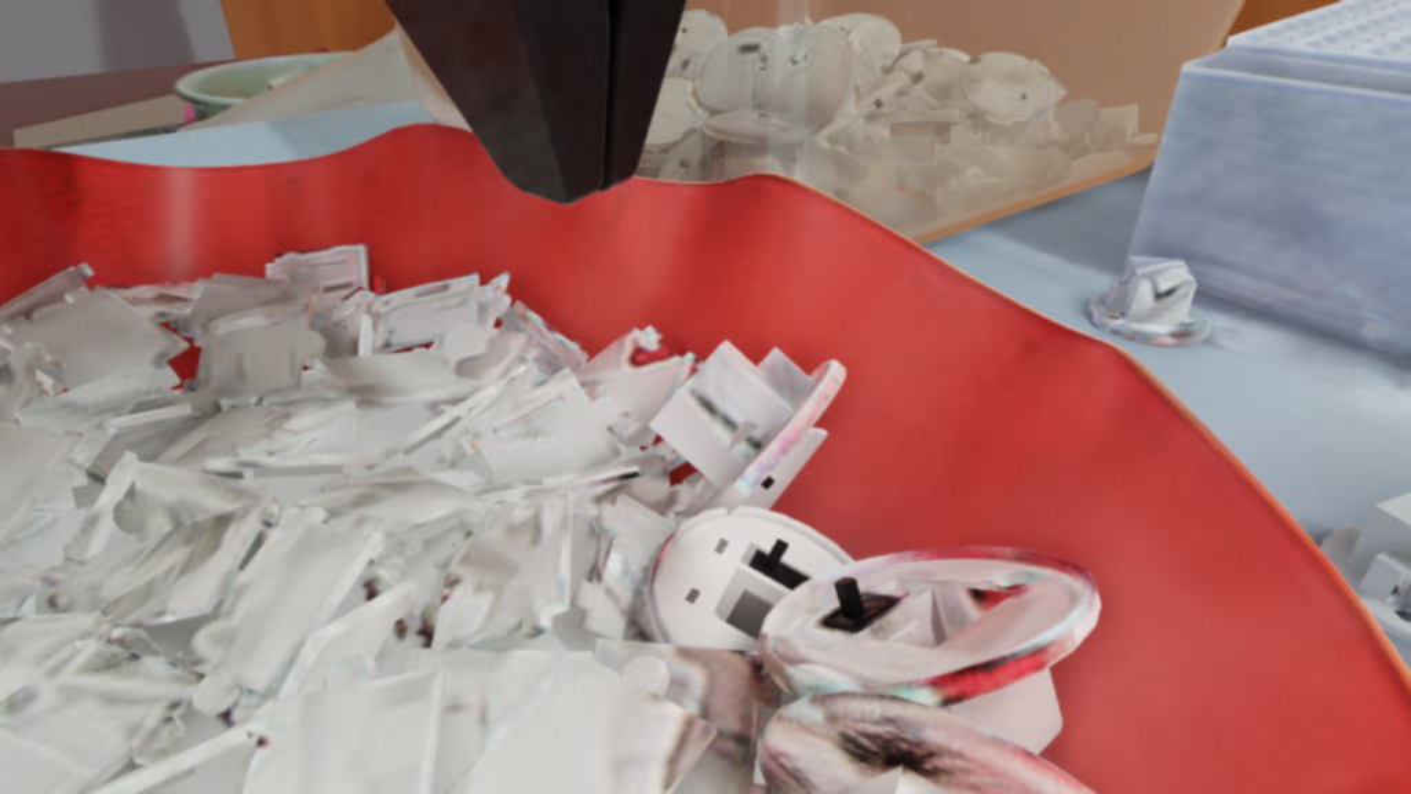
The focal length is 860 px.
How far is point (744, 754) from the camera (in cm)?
8.2
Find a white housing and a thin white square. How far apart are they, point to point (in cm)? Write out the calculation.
White housing: pixel (711, 423), depth ≈ 11.8 cm
Thin white square: pixel (409, 383), depth ≈ 13.3 cm
Gap across the image ≈ 4.7 cm
Depth gap = 13.3 - 11.8 = 1.5 cm
Distance = sqrt(gap across the image^2 + depth gap^2) = sqrt(4.7^2 + 1.5^2) = 4.9 cm
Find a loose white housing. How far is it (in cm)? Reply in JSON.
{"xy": [1148, 294], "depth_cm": 24.3}
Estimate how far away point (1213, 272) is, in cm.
26.5
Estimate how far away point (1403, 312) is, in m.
0.230
